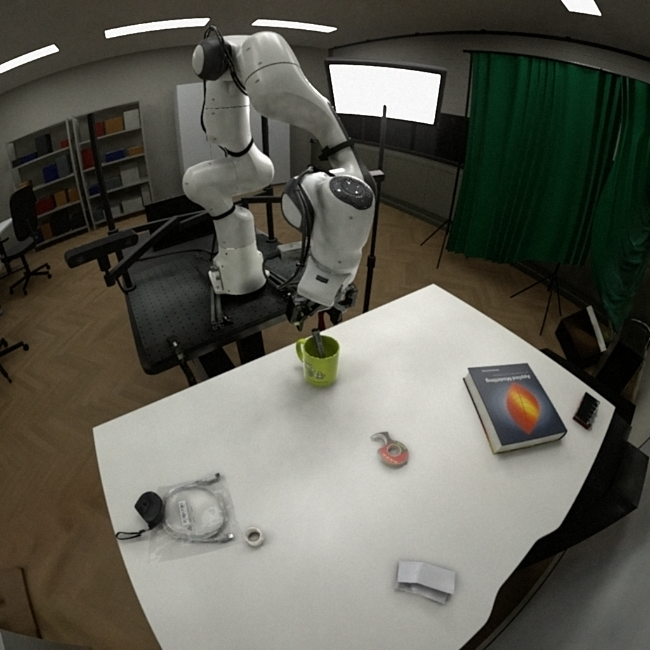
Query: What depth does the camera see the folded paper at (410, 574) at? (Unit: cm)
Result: 39.3
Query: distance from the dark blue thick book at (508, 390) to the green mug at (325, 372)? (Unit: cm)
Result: 45.1
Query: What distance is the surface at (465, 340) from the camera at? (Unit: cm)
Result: 89.7
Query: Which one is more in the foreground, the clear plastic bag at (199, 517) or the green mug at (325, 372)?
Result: clear plastic bag
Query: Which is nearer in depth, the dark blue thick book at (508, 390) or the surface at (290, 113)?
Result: surface at (290, 113)
